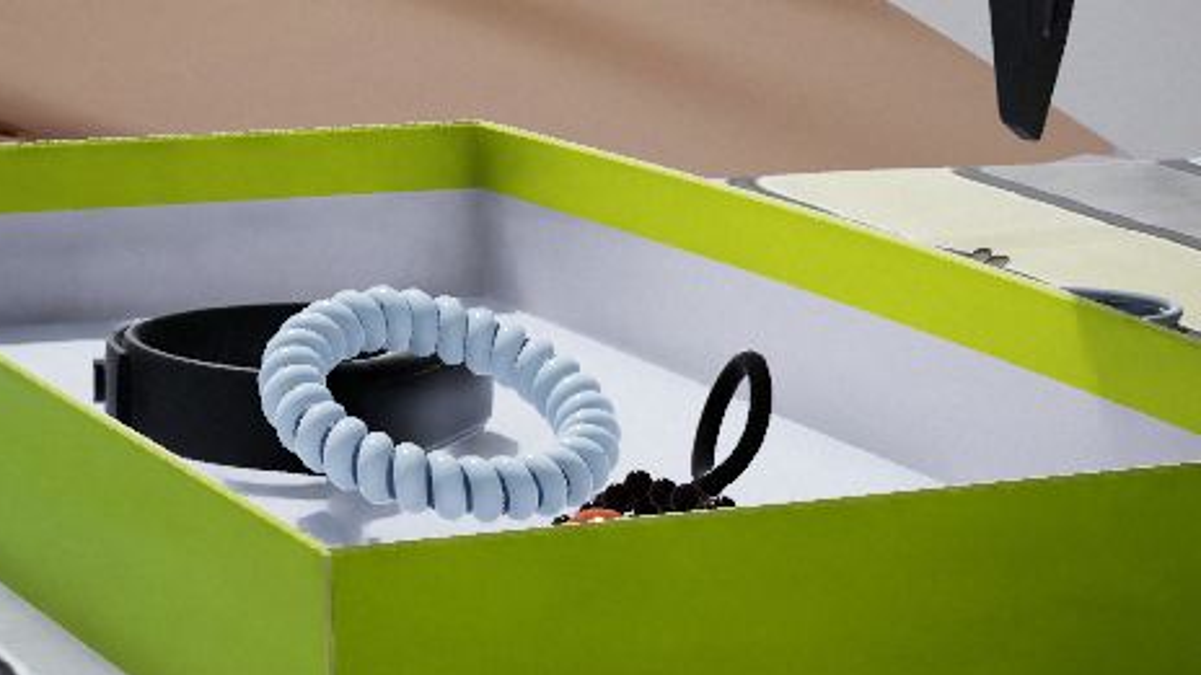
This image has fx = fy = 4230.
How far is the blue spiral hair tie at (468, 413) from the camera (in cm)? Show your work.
Physical size ≈ 5.2 cm
Edges: (261, 369), (618, 445)
Size in the image = √((618 − 261)² + (445 − 369)²) = 365 px
Distance from the camera = focal length × physical size / size in the image = 4230 × 5.2 / 365 = 60.3 cm
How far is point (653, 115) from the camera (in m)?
1.39
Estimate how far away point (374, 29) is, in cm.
143.1
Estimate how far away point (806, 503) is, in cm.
48.2
